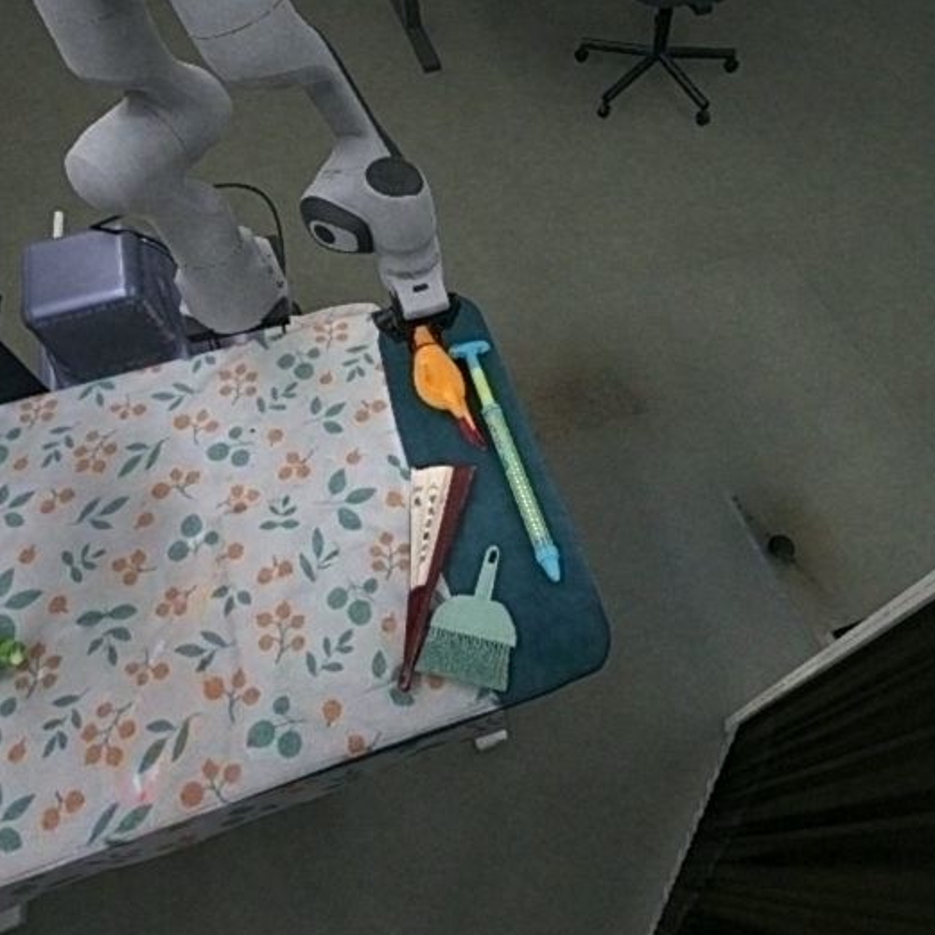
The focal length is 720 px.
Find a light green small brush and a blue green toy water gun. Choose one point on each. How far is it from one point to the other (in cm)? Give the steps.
Light green small brush: pixel (485, 670), depth: about 94.5 cm
Blue green toy water gun: pixel (533, 515), depth: about 103.9 cm
Offset across the image: about 20.2 cm
Depth offset = 103.9 - 94.5 = 9.4 cm
Distance = sqrt(offset across the image^2 + depth offset^2) = sqrt(20.2^2 + 9.4^2) = 22.3 cm
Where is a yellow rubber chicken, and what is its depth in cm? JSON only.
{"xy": [431, 372], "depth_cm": 111.1}
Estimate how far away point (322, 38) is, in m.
0.853
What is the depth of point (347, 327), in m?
1.259
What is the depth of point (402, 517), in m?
1.070
